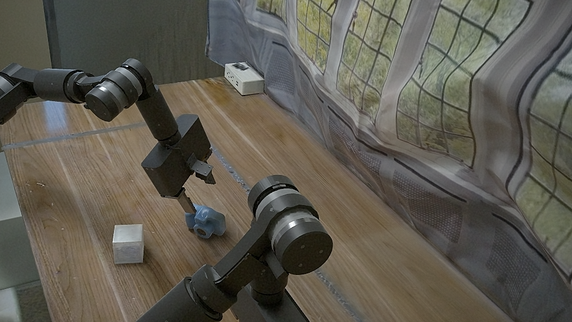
Judge whether the white cube at x=124, y=246 lies more than 0.8 meters away from the camera. Write 1 for yes and 0 for no. Answer: 1
How long would a straight line from the spot at pixel x=343, y=81 to the white cube at x=124, y=246 be? Give it in m. Digits only. Answer: 0.573
In terms of distance to the camera, which is greater: the white box at x=249, y=77 or the spot at pixel x=343, y=81? Answer: white box at x=249, y=77
Depth to the spot at pixel x=89, y=233, please. Give it in m. Digits only. Answer: 1.196
How far does the spot at pixel x=118, y=216 lie from the point of view of this shot? Give it in m. Digits only. Answer: 1.248
Guess how far the spot at pixel x=422, y=79 is from the lens. Give it in m. Digits only. Answer: 1.070
